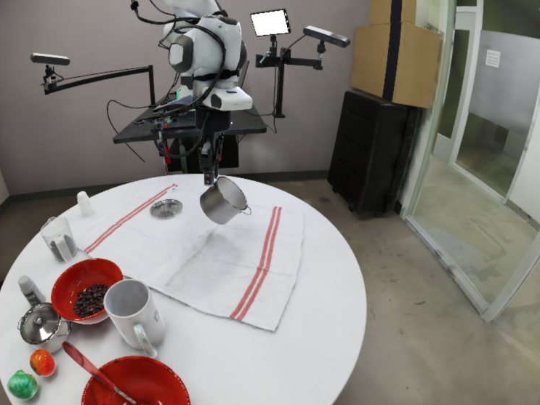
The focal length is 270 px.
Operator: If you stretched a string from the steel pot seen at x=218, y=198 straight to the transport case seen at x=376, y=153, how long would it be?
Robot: About 1435 mm, straight-line.
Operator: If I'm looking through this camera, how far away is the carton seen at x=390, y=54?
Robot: I'd say 1441 mm.
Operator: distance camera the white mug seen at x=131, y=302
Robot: Close to 408 mm.
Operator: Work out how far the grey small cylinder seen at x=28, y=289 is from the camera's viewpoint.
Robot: Around 370 mm.
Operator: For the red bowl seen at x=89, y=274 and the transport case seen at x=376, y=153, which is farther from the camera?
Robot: I think the transport case.
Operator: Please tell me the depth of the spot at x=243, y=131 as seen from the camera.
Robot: Approximately 954 mm.
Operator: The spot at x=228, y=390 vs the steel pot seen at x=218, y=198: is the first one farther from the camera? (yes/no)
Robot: no
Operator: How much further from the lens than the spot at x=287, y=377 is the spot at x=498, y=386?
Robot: Something like 406 mm.
